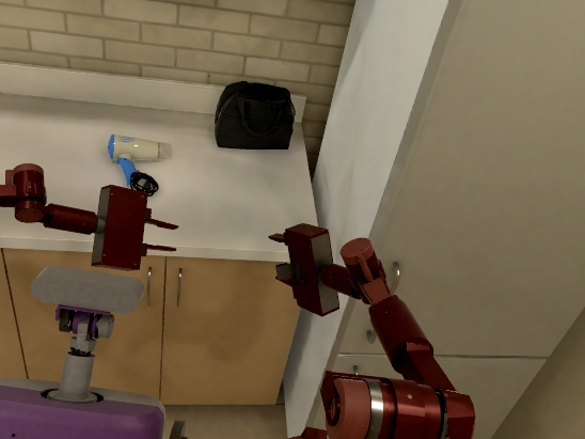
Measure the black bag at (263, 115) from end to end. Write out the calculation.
Real size ≈ 25.2 cm
Edges: (214, 115), (294, 115)
Size in the image = 294 - 214 = 80 px
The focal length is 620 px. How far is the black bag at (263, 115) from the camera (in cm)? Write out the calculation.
Distance = focal length · real size / size in the image = 620 · 25.2 / 80 = 195.3 cm
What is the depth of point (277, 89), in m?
1.94
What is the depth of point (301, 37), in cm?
195.4
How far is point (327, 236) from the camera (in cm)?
115.3
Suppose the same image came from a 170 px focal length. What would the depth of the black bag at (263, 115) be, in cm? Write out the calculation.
Distance = focal length · real size / size in the image = 170 · 25.2 / 80 = 53.5 cm
